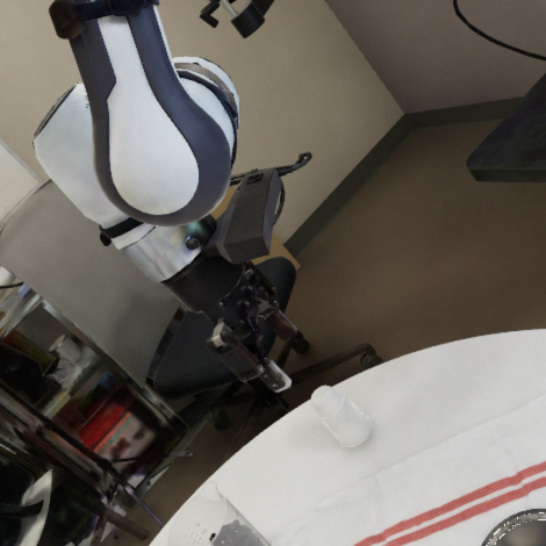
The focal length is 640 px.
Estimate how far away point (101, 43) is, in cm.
42.0
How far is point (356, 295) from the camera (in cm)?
239.9
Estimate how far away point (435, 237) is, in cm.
231.8
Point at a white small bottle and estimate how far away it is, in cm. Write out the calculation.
Location: (330, 411)
Opposite edges: (314, 390), (365, 441)
Apparent size = √((365 − 314)² + (441 − 390)²) = 72 px
Actual size ≈ 8.0 cm
Distance = focal length × actual size / apparent size = 640 × 8.0 / 72 = 71.1 cm
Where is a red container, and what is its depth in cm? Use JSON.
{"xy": [105, 429], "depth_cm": 234.1}
